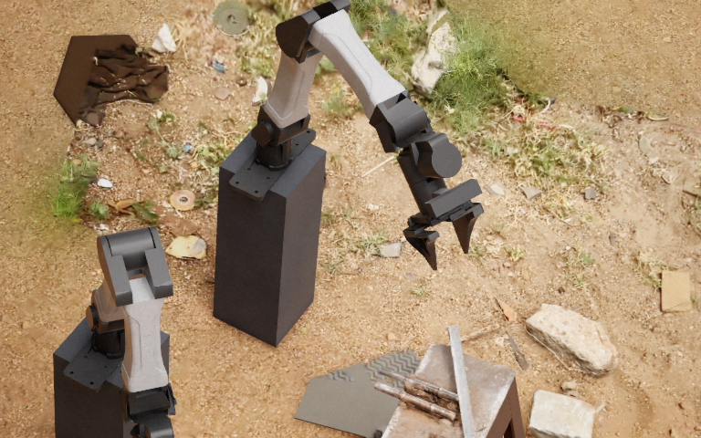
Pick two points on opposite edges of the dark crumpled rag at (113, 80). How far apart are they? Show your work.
Real size ~ 22.7 cm
Edges: (56, 83), (167, 79)
Size in the image = sqrt((167 - 56)**2 + (83 - 79)**2) = 111 px
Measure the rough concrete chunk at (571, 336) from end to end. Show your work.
Real size ~ 17.5 cm
Edges: (540, 309), (606, 368)
Size in the image = sqrt((606 - 540)**2 + (368 - 309)**2) = 89 px
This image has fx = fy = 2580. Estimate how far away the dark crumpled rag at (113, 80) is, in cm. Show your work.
Depth = focal length * real size / size in the image = 2580 * 22.7 / 111 = 527.6 cm
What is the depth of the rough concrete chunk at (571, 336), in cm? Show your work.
Depth = focal length * real size / size in the image = 2580 * 17.5 / 89 = 507.3 cm
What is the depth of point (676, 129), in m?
5.30
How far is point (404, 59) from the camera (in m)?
5.34
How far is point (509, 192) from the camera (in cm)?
514.2
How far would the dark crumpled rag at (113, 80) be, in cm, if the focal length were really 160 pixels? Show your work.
Depth = focal length * real size / size in the image = 160 * 22.7 / 111 = 32.7 cm
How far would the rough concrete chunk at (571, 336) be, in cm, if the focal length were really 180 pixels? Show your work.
Depth = focal length * real size / size in the image = 180 * 17.5 / 89 = 35.4 cm
